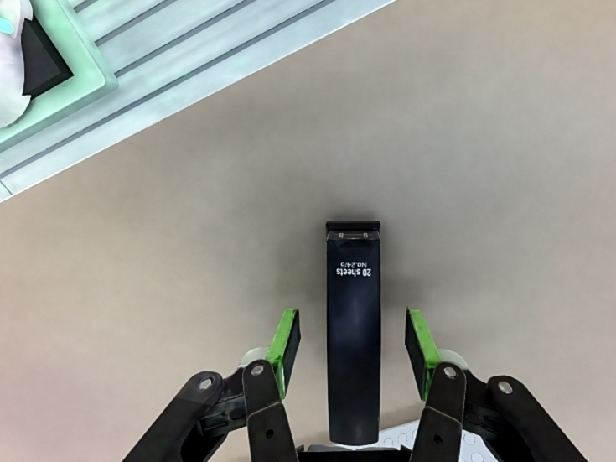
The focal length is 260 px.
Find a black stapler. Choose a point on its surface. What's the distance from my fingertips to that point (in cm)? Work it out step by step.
Where the fingertips would meet: at (352, 316), depth ≈ 15.5 cm
Black stapler: at (357, 398), depth ≈ 13.3 cm
Forward = object depth - fingertip depth = 13.3 - 15.5 = -2.2 cm
Right of the fingertips ≈ 0.2 cm
Down from the fingertips ≈ 3.5 cm
Distance = sqrt(forward^2 + right^2 + down^2) = sqrt((-2.2)^2 + 0.2^2 + 3.5^2) = 4.1 cm
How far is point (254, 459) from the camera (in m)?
0.071
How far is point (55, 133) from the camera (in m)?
0.286
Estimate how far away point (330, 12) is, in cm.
24.8
